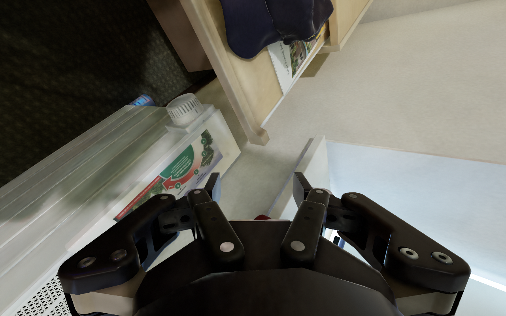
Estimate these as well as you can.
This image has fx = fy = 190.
The camera sees the spot at [288, 19] at a depth of 271 mm.
In this image, the spot at [83, 243] sits on the gripper's left.
The separation between the fingertips and the spot at [130, 195] measures 215 mm.
